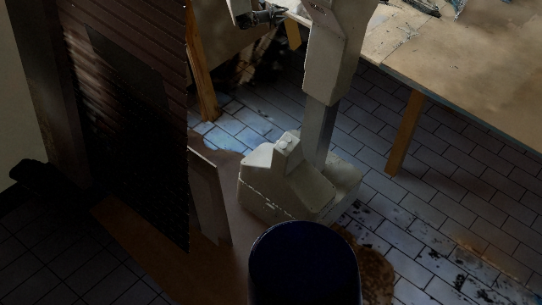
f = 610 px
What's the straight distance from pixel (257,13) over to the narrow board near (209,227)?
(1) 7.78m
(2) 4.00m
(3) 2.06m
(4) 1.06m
4
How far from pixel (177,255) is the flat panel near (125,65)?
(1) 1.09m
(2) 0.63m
1
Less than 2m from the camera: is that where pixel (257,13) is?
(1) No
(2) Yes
1
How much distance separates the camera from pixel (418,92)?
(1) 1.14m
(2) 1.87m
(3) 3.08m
3
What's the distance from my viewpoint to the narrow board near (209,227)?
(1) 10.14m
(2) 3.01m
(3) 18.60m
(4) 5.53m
2
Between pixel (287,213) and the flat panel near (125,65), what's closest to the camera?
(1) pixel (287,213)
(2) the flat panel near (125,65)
2
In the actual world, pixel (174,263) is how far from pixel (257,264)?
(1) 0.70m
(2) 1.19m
1
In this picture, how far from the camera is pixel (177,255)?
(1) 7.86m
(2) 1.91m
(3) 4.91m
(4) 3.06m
4
